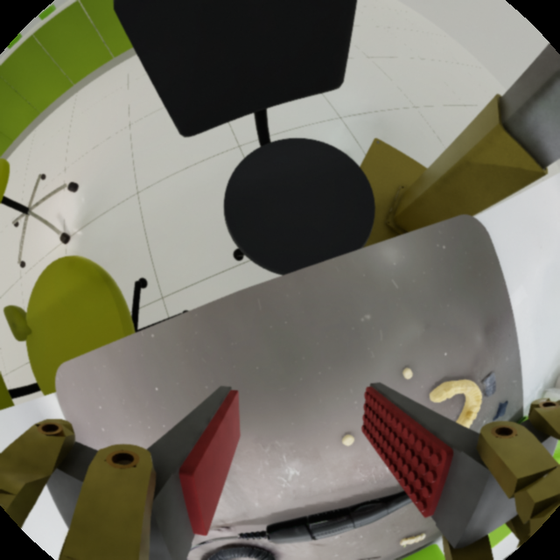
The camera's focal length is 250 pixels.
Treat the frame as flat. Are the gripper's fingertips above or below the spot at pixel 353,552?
above
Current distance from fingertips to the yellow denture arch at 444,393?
6.2 inches
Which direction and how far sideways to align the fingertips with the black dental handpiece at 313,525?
0.8 inches to the right
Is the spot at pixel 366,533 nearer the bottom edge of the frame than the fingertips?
yes
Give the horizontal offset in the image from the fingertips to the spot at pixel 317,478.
1.0 inches to the right
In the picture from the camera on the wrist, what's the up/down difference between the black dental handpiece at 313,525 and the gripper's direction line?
6.2 inches down
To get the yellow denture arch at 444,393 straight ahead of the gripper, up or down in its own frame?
down
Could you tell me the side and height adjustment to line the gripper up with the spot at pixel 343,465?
1.8 inches to the right; 3.9 inches down
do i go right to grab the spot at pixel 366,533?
yes
